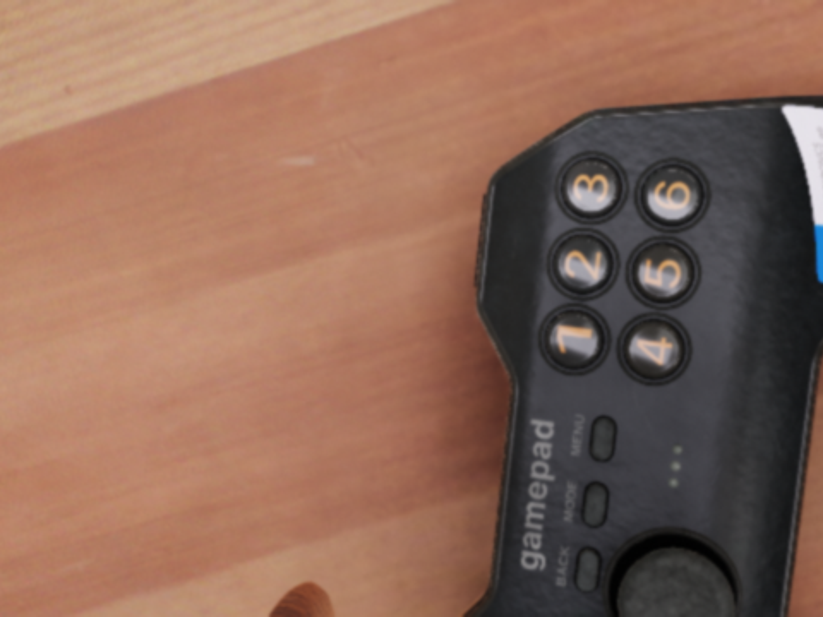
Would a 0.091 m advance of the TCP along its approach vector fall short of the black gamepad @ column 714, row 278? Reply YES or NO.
NO.
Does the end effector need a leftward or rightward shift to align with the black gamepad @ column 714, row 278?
Right, judging by the image.
